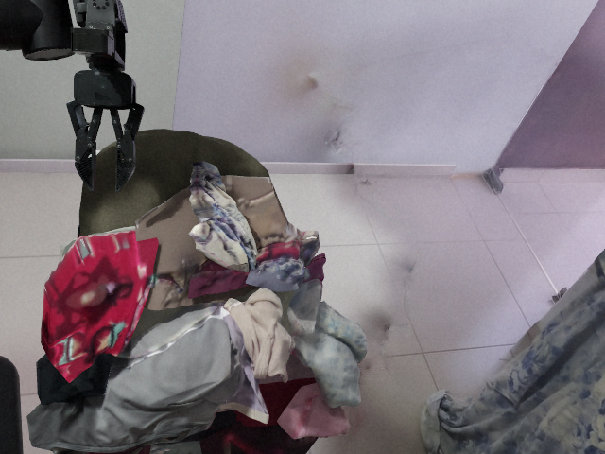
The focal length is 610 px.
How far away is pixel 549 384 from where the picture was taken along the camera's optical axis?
5.931ft

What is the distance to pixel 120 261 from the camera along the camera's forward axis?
2.887ft

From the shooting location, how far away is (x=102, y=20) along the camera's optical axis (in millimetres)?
832

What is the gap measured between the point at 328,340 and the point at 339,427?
0.489 ft

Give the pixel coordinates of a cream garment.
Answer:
(265, 344)

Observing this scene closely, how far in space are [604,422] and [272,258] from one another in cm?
121.2

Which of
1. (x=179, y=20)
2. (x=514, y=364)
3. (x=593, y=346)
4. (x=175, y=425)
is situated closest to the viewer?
(x=175, y=425)

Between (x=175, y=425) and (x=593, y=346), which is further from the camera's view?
(x=593, y=346)

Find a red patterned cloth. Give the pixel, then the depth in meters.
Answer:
[82, 322], 0.821 meters

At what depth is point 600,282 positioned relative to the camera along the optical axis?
5.459 feet

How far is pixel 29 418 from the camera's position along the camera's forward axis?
854 millimetres

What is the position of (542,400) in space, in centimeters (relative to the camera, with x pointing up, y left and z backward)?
(-52.6, -72.7, -184.1)

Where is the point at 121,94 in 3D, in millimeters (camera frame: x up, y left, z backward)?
(189, 258, -864)

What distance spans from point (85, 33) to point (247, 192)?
15.01 inches

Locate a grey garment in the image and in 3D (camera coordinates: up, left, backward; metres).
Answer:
[137,401], at (-0.233, 0.220, -0.809)

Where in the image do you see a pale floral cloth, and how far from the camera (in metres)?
(335,359), 0.999 metres

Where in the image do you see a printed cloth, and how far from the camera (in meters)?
(226, 244), 0.908 meters

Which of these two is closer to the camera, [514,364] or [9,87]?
[514,364]

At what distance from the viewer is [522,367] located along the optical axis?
189.5cm

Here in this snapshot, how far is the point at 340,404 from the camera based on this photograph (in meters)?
1.01

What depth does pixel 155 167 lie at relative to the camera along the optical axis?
42.40 inches

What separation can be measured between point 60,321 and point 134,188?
321 mm
